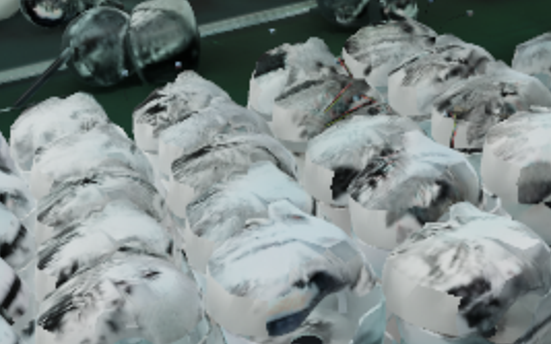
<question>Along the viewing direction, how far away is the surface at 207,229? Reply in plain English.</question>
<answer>It's 46.8 centimetres away.</answer>
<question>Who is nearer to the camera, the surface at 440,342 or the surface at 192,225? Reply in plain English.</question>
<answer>the surface at 440,342</answer>
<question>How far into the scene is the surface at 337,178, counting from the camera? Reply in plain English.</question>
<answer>Roughly 52.3 centimetres from the viewpoint.</answer>
